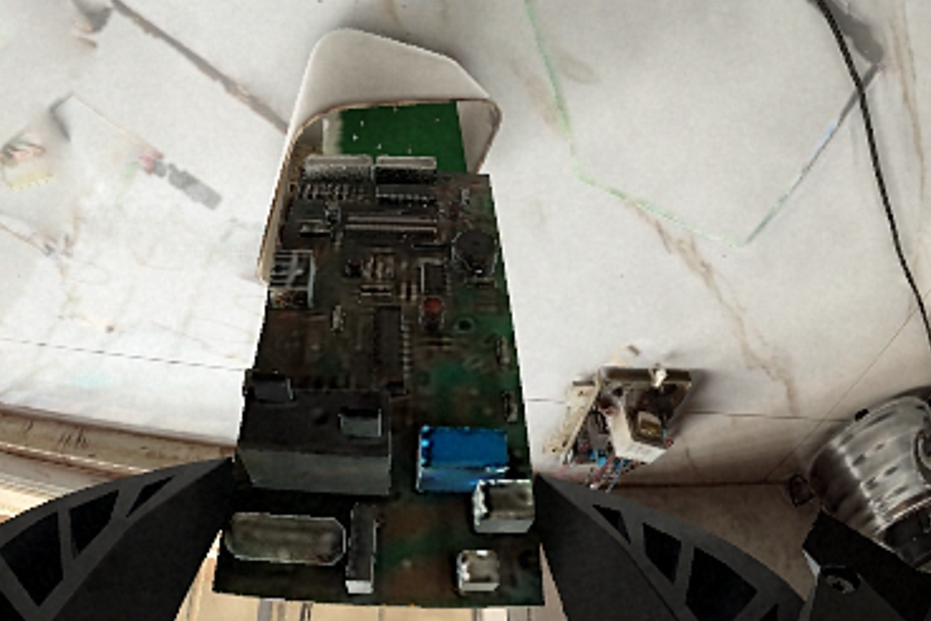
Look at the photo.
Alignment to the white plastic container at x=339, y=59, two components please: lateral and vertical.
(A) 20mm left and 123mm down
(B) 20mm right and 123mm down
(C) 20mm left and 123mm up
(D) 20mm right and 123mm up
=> (C)
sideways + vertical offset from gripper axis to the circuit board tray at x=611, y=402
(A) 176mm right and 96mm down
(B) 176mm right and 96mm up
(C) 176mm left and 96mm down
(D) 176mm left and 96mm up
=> (A)
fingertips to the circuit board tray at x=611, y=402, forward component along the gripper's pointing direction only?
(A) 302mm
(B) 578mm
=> (A)
